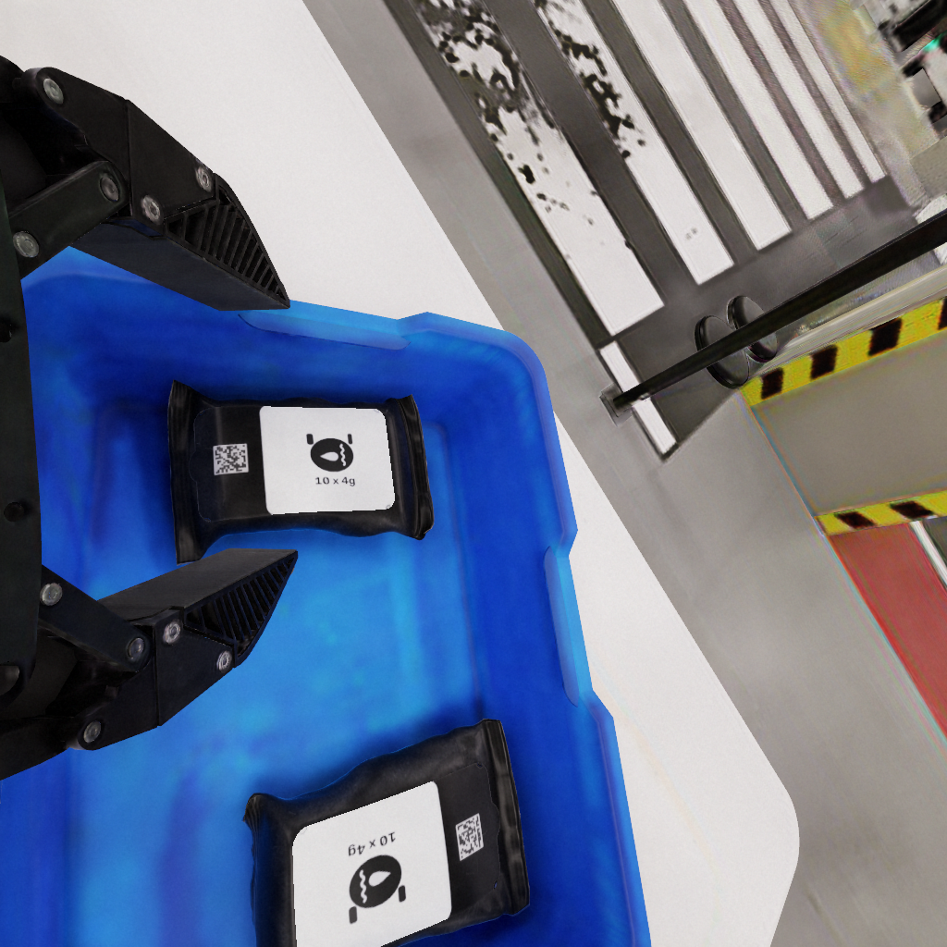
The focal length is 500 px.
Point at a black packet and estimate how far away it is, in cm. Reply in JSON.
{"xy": [294, 477], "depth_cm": 23.6}
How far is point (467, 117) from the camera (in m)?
1.64
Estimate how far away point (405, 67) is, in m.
1.55
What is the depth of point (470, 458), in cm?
30.8
